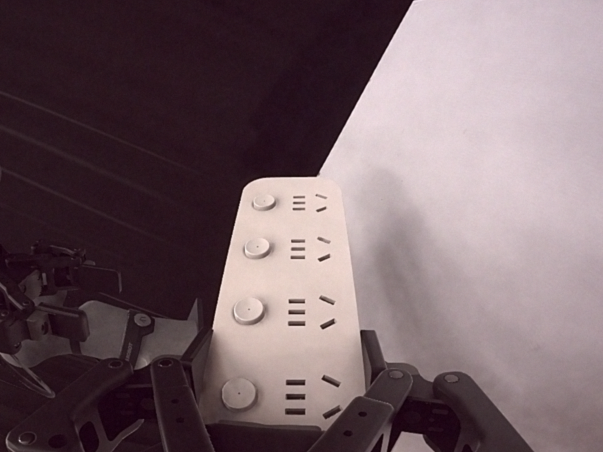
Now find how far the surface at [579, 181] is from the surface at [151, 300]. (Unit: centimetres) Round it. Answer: That's roughly 173 cm.
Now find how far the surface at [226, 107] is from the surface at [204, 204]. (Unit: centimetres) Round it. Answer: That's roughly 40 cm.
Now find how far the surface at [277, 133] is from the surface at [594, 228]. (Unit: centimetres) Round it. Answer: That's roughly 127 cm.
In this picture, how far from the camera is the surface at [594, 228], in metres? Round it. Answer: I'd estimate 0.12 m.
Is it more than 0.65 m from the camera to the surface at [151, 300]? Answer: Yes.
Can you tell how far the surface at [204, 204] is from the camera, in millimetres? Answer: The depth is 1363 mm.
